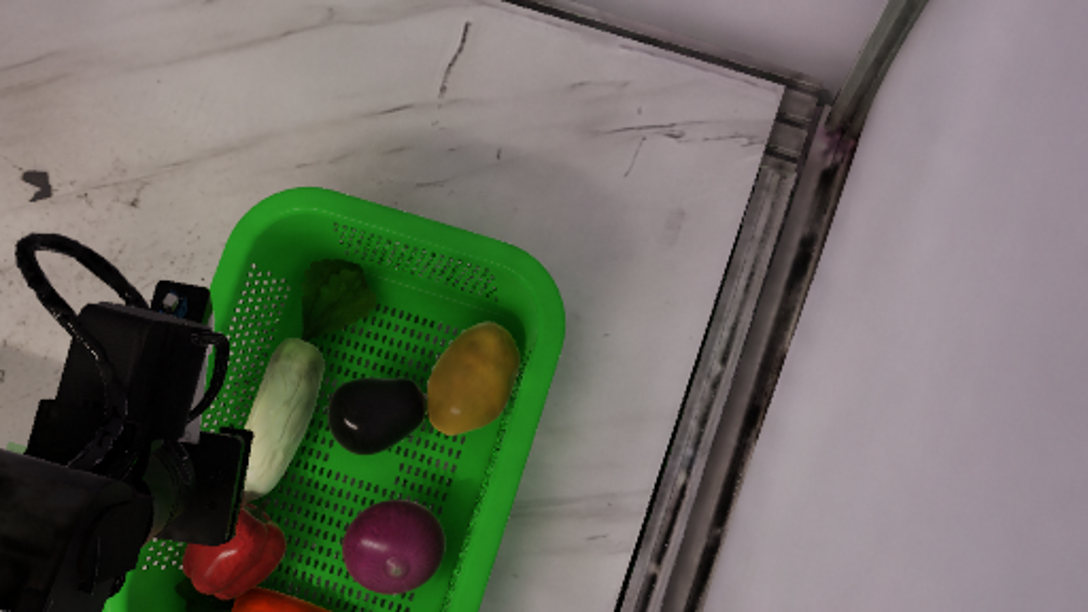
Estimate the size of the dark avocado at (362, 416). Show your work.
Actual span ≈ 7.4 cm
Edge pixels: (327, 416), (424, 416)
Span in pixels = 424 - 327 = 97 px
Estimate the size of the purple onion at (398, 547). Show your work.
Actual span ≈ 7.6 cm
Edge pixels: (342, 547), (445, 547)
Span in pixels = 445 - 342 = 103 px
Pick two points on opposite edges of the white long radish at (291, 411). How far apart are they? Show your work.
Actual span ≈ 20.2 cm
Edge pixels: (257, 499), (350, 261)
Span in pixels = √((350 - 257)² + (499 - 261)²) = 256 px
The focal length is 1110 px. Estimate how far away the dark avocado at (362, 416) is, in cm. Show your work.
Distance from the camera = focal length · actual span / span in pixels = 1110 · 7.4 / 97 = 84.7 cm
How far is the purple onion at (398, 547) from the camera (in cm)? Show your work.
Distance from the camera = focal length · actual span / span in pixels = 1110 · 7.6 / 103 = 81.9 cm
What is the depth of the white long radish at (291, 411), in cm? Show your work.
Distance from the camera = focal length · actual span / span in pixels = 1110 · 20.2 / 256 = 87.6 cm
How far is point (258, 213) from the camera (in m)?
0.824
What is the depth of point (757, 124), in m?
0.913
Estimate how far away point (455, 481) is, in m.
0.878
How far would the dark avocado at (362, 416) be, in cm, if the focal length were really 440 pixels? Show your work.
Distance from the camera = focal length · actual span / span in pixels = 440 · 7.4 / 97 = 33.6 cm
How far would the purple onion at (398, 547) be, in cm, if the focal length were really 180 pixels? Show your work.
Distance from the camera = focal length · actual span / span in pixels = 180 · 7.6 / 103 = 13.3 cm
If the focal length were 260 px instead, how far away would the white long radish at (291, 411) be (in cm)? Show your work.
Distance from the camera = focal length · actual span / span in pixels = 260 · 20.2 / 256 = 20.5 cm
